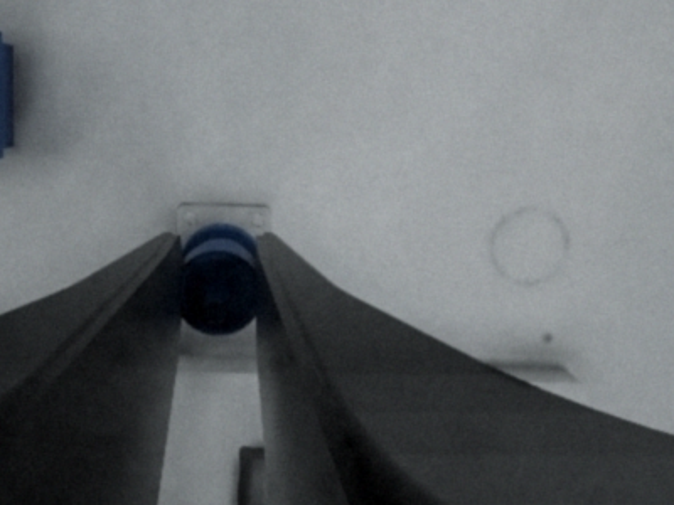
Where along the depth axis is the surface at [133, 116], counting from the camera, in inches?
Close to 4.6 in.
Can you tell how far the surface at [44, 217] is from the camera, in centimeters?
About 11.8 cm from the camera.
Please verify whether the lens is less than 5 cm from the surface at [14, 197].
No.
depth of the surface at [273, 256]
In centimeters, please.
Close to 7.9 cm.
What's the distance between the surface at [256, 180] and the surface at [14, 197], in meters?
Somewhere around 0.045 m.
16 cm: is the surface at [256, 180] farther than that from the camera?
No.
